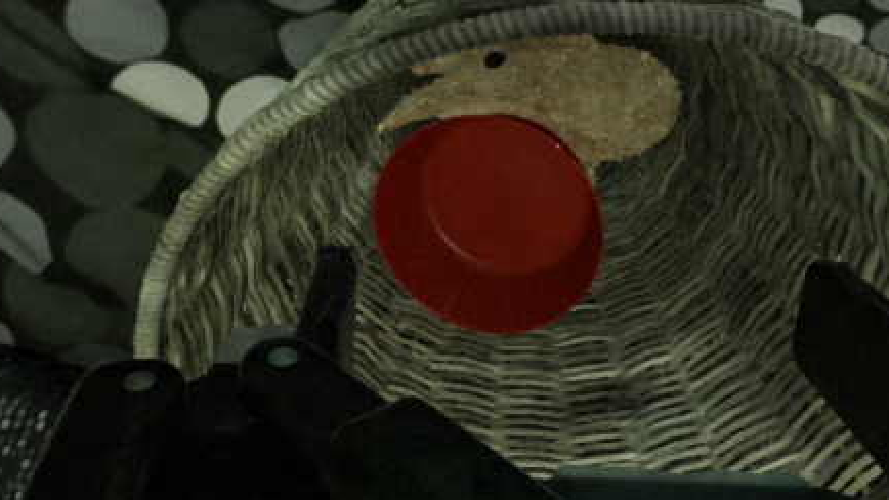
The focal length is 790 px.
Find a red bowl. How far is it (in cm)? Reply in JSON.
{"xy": [486, 259], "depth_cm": 45.4}
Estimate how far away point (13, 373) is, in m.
0.516
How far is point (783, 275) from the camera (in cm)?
35.7
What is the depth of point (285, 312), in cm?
35.7
